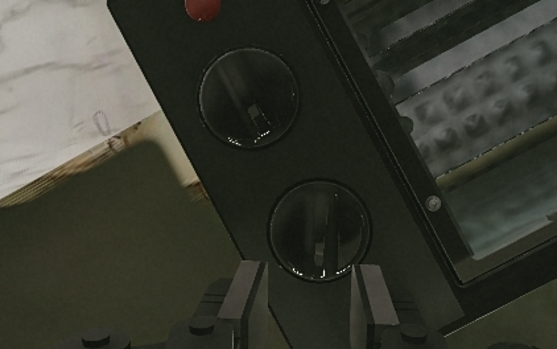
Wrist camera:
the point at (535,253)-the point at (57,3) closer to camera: The point at (535,253).
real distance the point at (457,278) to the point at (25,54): 22.3 centimeters.
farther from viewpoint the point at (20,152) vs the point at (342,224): The point at (20,152).
